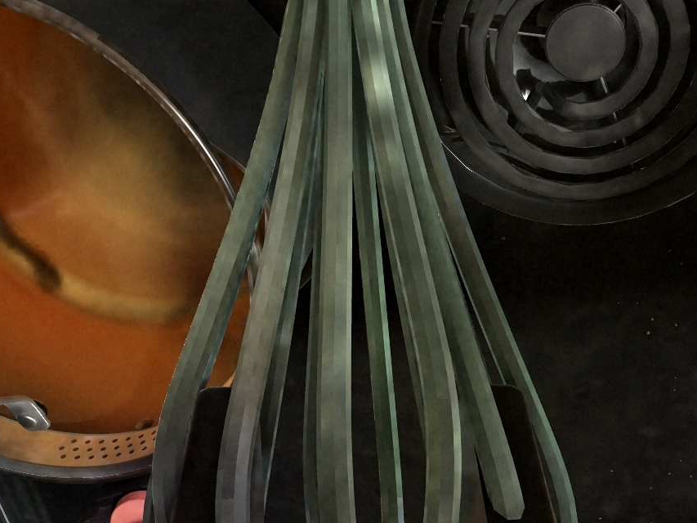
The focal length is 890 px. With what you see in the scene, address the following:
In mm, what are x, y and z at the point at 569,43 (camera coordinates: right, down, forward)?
(101, -99, 405)

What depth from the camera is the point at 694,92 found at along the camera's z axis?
0.401 meters

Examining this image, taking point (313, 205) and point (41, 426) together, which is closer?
point (41, 426)

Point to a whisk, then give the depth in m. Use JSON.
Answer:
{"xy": [337, 83], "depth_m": 0.102}

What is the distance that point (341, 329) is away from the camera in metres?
0.084

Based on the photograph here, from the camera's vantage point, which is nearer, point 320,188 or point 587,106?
point 320,188

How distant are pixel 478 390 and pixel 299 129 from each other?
0.118ft

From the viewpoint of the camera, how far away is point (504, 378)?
104mm

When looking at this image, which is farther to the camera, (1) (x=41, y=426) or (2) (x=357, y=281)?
(2) (x=357, y=281)

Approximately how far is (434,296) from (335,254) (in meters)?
0.011

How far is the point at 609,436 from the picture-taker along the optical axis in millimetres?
515

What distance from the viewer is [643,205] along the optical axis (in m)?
0.439

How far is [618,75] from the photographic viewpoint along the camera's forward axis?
0.446 m

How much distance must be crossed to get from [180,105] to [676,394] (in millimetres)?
329

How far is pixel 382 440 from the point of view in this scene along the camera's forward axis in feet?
0.399

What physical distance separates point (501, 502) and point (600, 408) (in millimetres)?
448

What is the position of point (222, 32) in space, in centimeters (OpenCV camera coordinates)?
(-5.2, -9.5, 36.8)

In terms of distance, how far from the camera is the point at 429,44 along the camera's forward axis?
1.428 ft
